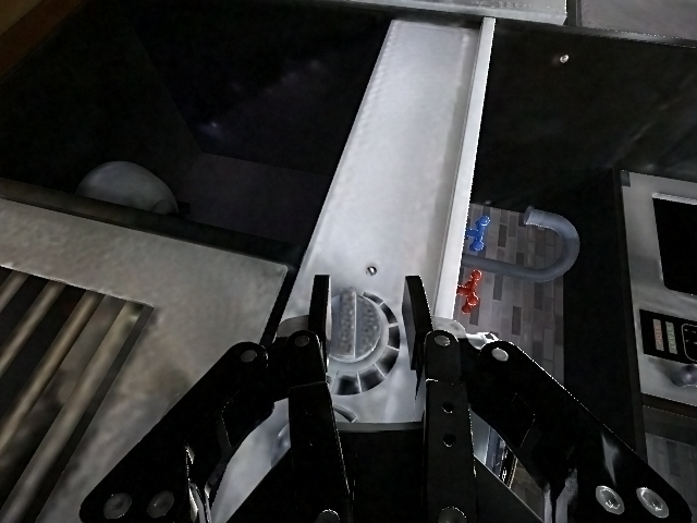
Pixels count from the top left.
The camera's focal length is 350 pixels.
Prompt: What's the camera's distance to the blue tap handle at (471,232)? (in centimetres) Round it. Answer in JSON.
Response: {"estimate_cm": 48}

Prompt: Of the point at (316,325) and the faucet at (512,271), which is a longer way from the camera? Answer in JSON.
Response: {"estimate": "faucet at (512,271)"}

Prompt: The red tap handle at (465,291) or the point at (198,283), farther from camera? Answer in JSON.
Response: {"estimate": "red tap handle at (465,291)"}

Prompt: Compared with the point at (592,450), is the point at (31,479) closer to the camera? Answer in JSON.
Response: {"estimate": false}

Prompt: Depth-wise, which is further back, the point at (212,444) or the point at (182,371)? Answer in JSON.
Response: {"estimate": "point at (182,371)"}

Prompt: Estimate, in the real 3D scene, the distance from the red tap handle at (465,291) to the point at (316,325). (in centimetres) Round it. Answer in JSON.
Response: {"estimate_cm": 35}

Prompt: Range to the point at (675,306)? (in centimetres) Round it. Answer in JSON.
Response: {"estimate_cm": 36}

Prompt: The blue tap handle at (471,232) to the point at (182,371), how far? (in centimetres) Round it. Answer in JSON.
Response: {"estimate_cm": 39}

